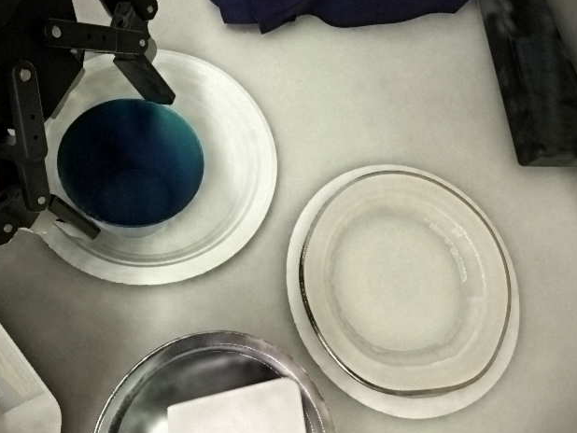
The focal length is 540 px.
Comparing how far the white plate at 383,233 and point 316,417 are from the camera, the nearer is point 316,417.
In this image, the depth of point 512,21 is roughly 474mm.
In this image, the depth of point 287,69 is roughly 438mm.
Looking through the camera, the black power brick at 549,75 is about 465mm away.
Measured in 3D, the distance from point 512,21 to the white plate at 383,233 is 232mm.
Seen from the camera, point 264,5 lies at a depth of 425mm.
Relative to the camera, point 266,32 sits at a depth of 439mm.
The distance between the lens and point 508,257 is 420mm.
